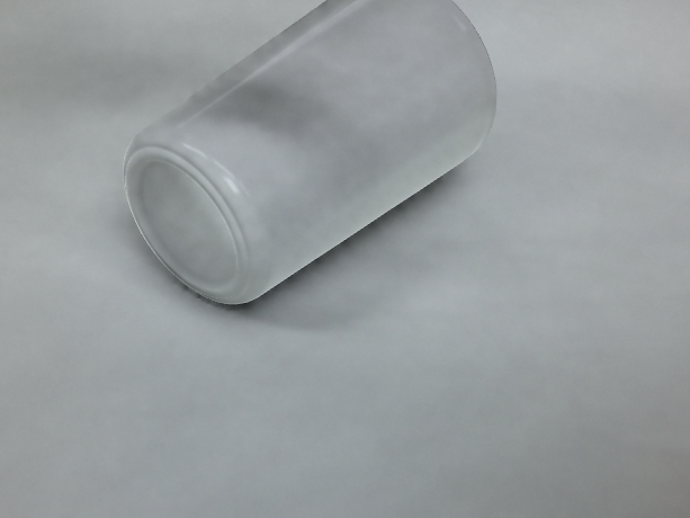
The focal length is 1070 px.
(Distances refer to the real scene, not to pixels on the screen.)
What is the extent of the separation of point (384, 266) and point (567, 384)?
0.088 metres

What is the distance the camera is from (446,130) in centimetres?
39.6

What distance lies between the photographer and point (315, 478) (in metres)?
0.315

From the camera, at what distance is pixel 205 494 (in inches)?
12.23

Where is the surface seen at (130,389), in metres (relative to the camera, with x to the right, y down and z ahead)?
(-0.070, 0.042, 0.349)

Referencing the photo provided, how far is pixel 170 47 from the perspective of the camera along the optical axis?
56.8 cm

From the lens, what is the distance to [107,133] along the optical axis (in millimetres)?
492

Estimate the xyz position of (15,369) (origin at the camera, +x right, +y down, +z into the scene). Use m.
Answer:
(-0.111, 0.037, 0.359)

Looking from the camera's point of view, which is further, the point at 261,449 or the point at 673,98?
the point at 673,98

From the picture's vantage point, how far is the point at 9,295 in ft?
1.288

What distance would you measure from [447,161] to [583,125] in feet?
0.339

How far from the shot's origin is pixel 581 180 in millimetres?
445

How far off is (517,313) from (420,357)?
0.042 meters

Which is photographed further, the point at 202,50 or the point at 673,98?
the point at 202,50

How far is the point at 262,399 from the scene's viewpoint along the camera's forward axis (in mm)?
343

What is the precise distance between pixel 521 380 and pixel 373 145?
0.311 ft

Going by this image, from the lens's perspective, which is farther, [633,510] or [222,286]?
[222,286]
